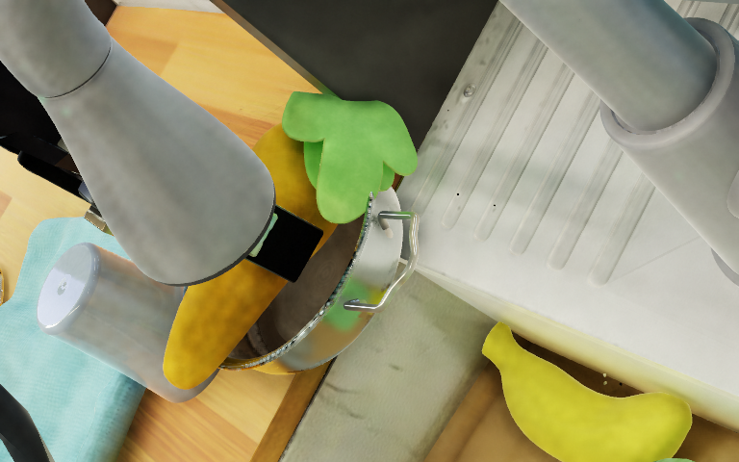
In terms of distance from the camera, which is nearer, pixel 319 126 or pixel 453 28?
pixel 319 126

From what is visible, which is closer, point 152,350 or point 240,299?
point 240,299

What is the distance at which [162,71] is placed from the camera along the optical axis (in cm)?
60.9

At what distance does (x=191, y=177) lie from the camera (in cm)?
23.4

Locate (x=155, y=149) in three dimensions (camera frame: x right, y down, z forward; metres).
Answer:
(-0.044, -0.017, 0.228)

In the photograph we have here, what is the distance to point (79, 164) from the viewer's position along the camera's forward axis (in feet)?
0.76

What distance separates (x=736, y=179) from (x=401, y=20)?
18.3 cm

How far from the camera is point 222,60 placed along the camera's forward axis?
1.858 ft

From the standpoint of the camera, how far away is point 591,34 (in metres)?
0.22

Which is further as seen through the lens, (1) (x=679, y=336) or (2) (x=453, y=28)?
(2) (x=453, y=28)

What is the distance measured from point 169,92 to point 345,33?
0.17m

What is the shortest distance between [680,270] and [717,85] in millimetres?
91

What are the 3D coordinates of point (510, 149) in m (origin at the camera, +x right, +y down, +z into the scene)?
(0.049, -0.028, 0.390)

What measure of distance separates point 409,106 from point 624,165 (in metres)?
0.10

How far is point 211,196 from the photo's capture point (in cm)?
23.8

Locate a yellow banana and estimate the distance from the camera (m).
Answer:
(529, 390), 0.423 m

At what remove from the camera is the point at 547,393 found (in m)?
0.42

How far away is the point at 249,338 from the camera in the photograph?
0.44m
